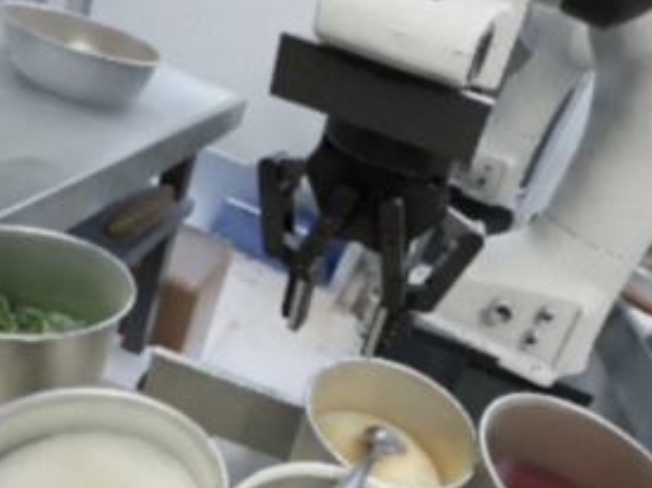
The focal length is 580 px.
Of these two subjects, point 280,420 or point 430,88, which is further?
point 280,420

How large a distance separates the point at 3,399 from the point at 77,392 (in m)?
0.061

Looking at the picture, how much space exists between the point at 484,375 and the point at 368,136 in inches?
15.08

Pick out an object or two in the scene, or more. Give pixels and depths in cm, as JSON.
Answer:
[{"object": "steel bowl", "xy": [46, 62], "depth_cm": 68.1}]

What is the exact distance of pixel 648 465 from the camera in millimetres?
392

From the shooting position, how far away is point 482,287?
22.55 inches

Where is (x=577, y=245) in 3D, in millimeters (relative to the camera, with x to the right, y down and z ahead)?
(245, 1, 546)

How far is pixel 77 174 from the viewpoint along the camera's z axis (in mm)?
552

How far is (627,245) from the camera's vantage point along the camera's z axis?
0.534m

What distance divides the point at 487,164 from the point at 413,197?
85.4 centimetres

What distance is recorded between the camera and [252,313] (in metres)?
2.048

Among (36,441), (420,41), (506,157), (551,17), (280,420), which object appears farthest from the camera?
(506,157)

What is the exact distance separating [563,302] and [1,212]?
48.3 cm

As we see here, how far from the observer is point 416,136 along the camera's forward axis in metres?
0.243

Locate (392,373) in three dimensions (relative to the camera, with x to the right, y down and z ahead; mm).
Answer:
(51, 98, 430)

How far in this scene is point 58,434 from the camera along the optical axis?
1.039ft

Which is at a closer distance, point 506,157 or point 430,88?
point 430,88

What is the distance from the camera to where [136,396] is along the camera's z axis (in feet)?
1.063
